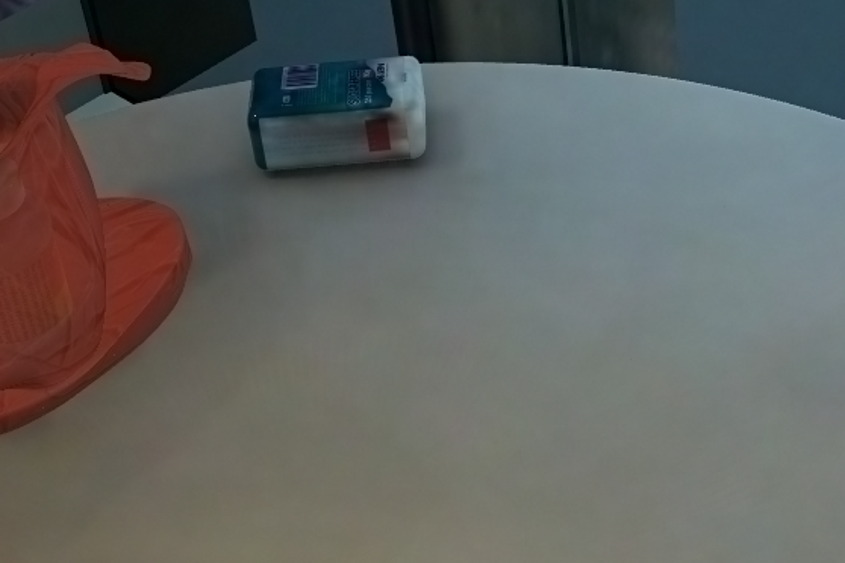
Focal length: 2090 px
**Question:** Quick check: how far is the teal packet at (376, 102) from the red plastic bag at (40, 244)? Answer in centimeters. Return JSON.
**Answer:** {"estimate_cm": 23.1}

**Question:** how long the teal packet is? Answer in centimeters. Return JSON.
**Answer:** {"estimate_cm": 9.7}

**Question:** How far is the teal packet from where the picture was taken? Answer in centimeters. Return JSON.
**Answer:** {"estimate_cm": 114.1}

**Question:** i need the depth for the red plastic bag
Answer in centimeters. Return JSON.
**Answer:** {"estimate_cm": 97.5}

